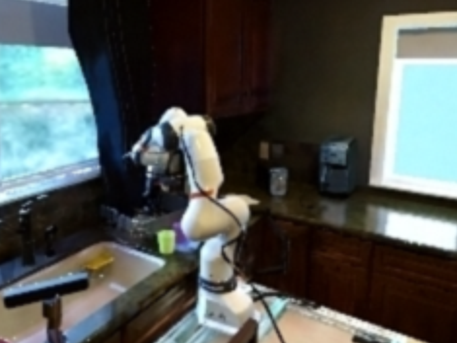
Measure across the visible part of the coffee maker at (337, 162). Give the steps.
Actual size: about 39.2 cm
Edge pixels: (334, 198), (340, 136)
Apparent size = sqrt((340 - 334)^2 + (198 - 136)^2) = 62 px
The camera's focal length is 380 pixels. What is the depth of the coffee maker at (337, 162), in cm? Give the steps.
Depth = focal length * actual size / apparent size = 380 * 39.2 / 62 = 240.3 cm
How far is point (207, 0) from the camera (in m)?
1.93
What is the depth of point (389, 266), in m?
1.86
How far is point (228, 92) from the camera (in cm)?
221.4
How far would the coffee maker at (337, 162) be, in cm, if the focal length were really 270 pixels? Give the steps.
Depth = focal length * actual size / apparent size = 270 * 39.2 / 62 = 170.7 cm
